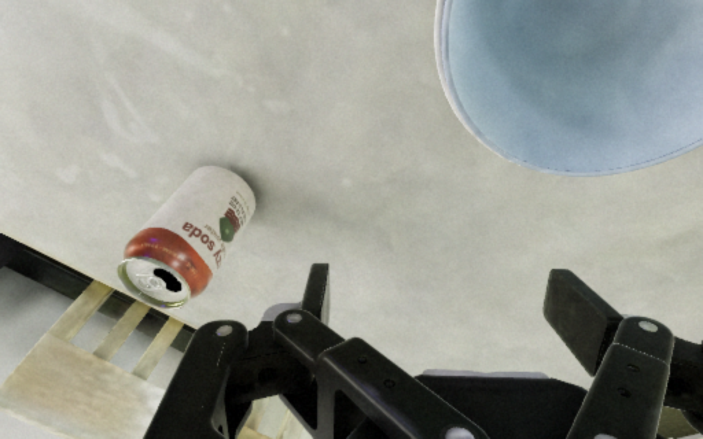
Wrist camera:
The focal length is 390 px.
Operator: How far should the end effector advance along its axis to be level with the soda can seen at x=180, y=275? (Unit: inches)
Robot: 4 in
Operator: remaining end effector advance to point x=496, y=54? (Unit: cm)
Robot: 10 cm
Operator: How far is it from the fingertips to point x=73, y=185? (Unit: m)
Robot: 0.41 m
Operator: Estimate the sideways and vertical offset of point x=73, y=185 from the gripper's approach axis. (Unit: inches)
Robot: 13 in left; 1 in down
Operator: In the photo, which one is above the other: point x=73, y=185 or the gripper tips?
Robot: Point x=73, y=185
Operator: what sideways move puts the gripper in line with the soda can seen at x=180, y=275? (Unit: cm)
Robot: 16 cm left
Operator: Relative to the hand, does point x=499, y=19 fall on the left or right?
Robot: Right
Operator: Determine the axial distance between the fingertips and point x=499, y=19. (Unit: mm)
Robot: 100 mm
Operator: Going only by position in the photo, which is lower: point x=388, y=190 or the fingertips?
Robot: The fingertips
